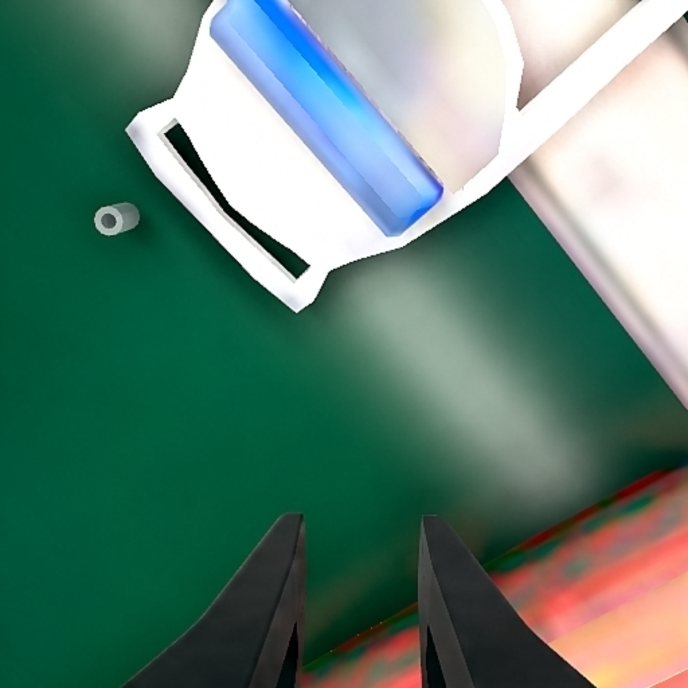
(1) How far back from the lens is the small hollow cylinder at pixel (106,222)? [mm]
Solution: about 145 millimeters
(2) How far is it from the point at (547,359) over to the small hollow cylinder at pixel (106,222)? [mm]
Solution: about 87 millimeters
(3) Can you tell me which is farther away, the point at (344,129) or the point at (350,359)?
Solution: the point at (350,359)
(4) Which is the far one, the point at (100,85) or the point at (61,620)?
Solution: the point at (61,620)
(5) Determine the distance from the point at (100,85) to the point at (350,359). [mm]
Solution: about 70 millimeters
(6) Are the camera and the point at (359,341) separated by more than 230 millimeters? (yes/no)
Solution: no
